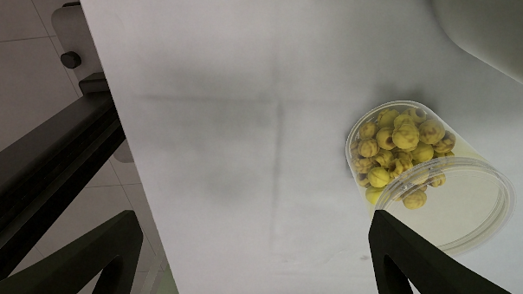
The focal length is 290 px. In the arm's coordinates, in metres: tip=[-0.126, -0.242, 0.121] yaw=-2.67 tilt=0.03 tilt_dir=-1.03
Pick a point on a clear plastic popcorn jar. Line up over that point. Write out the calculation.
Clear plastic popcorn jar: pixel (415, 131)
Where the gripper would land: (265, 65)
Error right in the image: about 0.121 m
Error up in the image: about -0.035 m
Image right, in the arm's axes = (cos(yaw), sin(yaw)) = (cos(-2.67), sin(-2.67)) = (-0.891, -0.454)
Image up, in the arm's axes = (-sin(yaw), cos(yaw)) = (0.454, -0.891)
Move = error right * image right + error up * image up = 0.121 * (-0.891, -0.454) + (-0.035) * (0.454, -0.891) = (-0.124, -0.024) m
Target = tip + move = (-0.126, -0.242) + (-0.124, -0.024) = (-0.250, -0.266) m
Length of the move = sqrt((-0.124)^2 + (-0.024)^2) = 0.126 m
Lined up before moving (within 0.02 m)? 0.126 >= 0.02, so no
